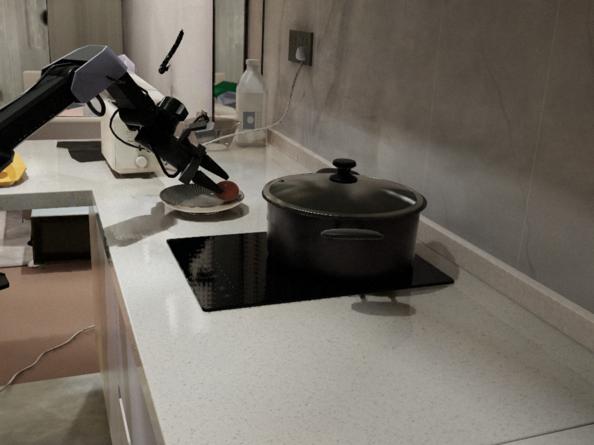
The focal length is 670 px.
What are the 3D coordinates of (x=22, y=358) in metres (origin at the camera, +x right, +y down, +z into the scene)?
(-0.999, 0.497, 2.429)

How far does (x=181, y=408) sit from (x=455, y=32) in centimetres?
80.9

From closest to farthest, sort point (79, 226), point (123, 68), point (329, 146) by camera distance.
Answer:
point (123, 68) < point (329, 146) < point (79, 226)

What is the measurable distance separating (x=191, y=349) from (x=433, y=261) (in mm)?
523

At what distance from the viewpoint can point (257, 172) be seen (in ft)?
5.791

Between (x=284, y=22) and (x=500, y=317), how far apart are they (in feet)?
4.212

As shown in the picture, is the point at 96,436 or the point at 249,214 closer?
the point at 249,214

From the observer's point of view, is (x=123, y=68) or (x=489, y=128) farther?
(x=123, y=68)

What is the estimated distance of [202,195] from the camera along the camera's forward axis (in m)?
1.489

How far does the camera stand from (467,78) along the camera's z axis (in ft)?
3.781

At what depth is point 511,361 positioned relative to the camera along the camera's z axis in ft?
2.853

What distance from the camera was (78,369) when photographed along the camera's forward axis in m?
2.376

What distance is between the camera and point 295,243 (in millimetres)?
1075

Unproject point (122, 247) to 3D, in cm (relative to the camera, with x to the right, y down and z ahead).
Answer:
(-31.4, 4.5, 119.7)

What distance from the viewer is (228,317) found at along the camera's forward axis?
95.4 centimetres

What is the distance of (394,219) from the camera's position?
3.417 feet

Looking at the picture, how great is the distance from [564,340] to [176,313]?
0.548m
